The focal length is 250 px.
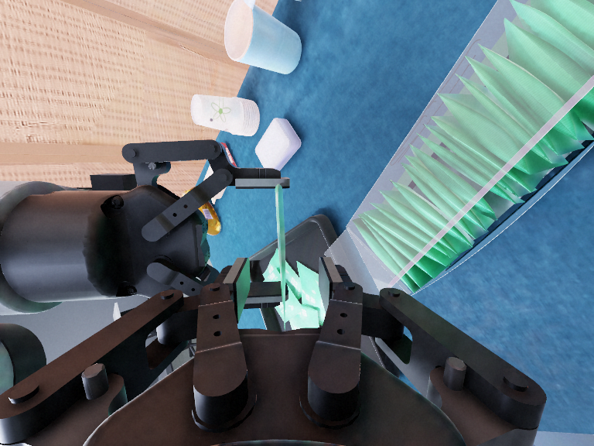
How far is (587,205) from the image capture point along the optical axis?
8.48 inches

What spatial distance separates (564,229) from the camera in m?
0.23

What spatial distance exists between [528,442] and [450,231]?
0.592ft

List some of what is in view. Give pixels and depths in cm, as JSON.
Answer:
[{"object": "green packet", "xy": [279, 228], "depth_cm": 14.6}, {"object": "light blue pitcher", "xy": [261, 32], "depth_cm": 35.6}, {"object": "white rounded block", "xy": [281, 137], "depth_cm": 43.5}]

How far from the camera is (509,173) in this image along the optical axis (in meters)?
0.18

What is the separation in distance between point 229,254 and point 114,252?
1.843 feet

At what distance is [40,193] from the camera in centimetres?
16.6

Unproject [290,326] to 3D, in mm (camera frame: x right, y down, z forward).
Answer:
(-14, 227, 552)

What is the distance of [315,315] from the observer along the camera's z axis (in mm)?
464

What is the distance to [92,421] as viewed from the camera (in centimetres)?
6.2

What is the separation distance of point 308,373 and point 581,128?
244 mm

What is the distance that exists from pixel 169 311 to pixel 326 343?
0.07 m

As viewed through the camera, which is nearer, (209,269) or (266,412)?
(266,412)

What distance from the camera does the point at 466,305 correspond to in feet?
0.97

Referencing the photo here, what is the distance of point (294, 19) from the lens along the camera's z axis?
41.4 cm

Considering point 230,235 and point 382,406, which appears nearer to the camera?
point 382,406

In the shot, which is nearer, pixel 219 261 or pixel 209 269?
pixel 209 269

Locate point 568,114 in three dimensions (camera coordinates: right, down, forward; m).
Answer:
(0.171, -0.068, 0.158)
